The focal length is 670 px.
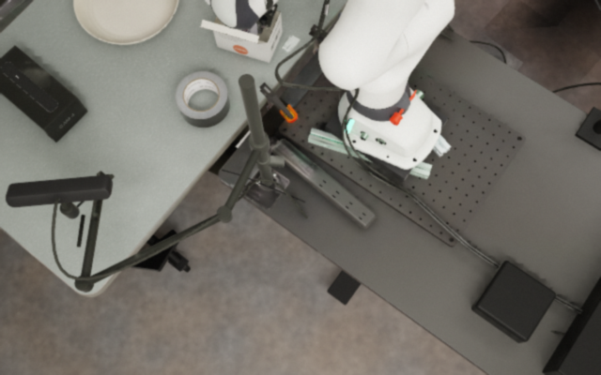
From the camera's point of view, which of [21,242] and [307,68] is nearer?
[21,242]

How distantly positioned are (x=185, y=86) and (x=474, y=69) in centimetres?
65.6

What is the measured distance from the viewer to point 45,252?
1.423 m

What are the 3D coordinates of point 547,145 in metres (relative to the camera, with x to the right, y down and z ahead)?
(0.543, -0.092, 1.465)

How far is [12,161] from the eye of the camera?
1487mm

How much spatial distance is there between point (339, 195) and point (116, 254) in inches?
19.28

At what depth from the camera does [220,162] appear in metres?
2.267

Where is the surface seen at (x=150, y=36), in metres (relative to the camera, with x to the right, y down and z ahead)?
(-0.345, -0.349, 1.535)

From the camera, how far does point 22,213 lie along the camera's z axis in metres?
1.451

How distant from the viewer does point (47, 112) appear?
1.439 meters

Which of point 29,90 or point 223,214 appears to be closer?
point 223,214

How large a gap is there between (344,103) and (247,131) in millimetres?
948

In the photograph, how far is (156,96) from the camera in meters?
1.529

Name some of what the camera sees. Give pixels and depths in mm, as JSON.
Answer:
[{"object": "power strip", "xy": [363, 217], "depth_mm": 1402}]

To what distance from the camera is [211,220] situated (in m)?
1.158

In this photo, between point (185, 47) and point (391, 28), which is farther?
point (185, 47)

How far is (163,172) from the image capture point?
1473mm

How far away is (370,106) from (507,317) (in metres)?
0.492
